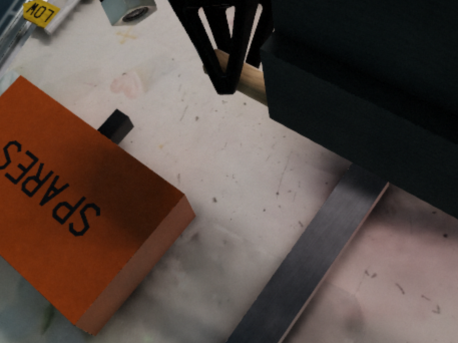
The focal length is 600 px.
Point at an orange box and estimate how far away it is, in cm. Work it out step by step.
Pixel: (83, 227)
Edge pixels: (5, 260), (133, 125)
Apparent size = sqrt((133 - 5)**2 + (260 - 125)**2) = 186 px
Actual size ~ 17.4 cm
Depth = focal length * actual size / apparent size = 600 * 17.4 / 186 = 56.1 cm
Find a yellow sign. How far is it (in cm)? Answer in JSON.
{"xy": [43, 12], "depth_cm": 68.4}
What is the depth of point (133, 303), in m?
0.53
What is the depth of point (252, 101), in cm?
59.1
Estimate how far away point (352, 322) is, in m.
0.48
